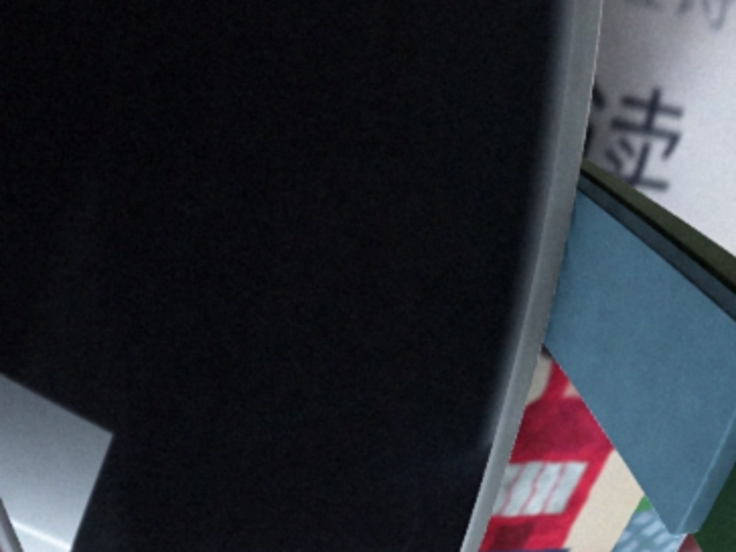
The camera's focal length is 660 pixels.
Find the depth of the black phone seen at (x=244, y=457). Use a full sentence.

The estimated depth of the black phone seen at (x=244, y=457) from the camera is 3.4 inches.

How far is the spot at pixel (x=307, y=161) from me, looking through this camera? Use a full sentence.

From the lens, the spot at pixel (x=307, y=161) is about 2.7 inches away.

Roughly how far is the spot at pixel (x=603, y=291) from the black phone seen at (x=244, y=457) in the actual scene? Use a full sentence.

The vector from the spot at pixel (x=603, y=291) to the black phone seen at (x=244, y=457) has a length of 2.0 inches.

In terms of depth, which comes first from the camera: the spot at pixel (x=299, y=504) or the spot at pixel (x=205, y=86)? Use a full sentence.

Of the spot at pixel (x=299, y=504) and the spot at pixel (x=205, y=86), the one in front from the camera's view is the spot at pixel (x=205, y=86).

